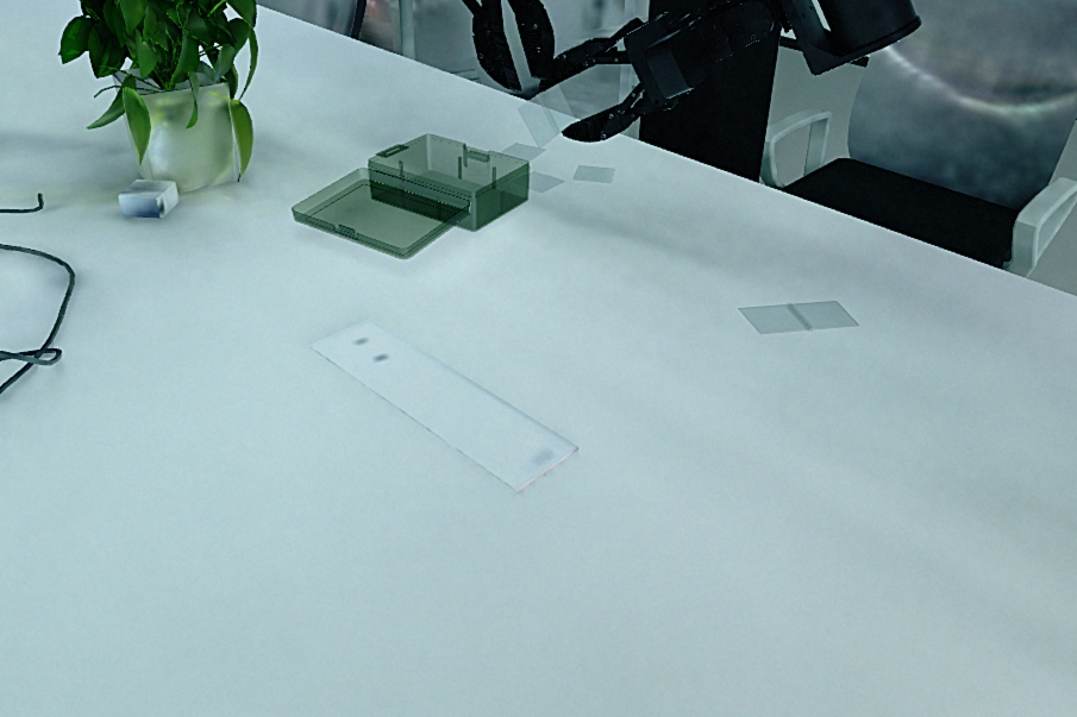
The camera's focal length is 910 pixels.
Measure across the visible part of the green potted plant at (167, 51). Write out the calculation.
Actual size ≈ 23.7 cm
Edges: (60, 47), (257, 56)
Apparent size = √((257 - 60)² + (56 - 47)²) = 197 px
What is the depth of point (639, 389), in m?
0.782
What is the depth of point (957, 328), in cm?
89.9
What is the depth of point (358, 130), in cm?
128.6
